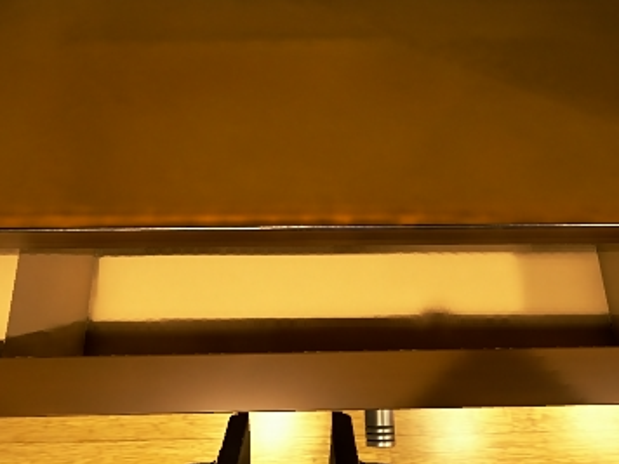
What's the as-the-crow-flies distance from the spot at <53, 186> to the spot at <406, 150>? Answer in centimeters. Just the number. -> 10.6
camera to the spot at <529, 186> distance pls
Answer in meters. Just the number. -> 0.144
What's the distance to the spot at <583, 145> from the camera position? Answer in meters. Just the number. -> 0.149
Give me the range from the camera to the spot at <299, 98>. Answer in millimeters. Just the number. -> 151
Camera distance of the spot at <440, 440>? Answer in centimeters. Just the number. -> 113.0
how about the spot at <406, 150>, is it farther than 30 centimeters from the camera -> No
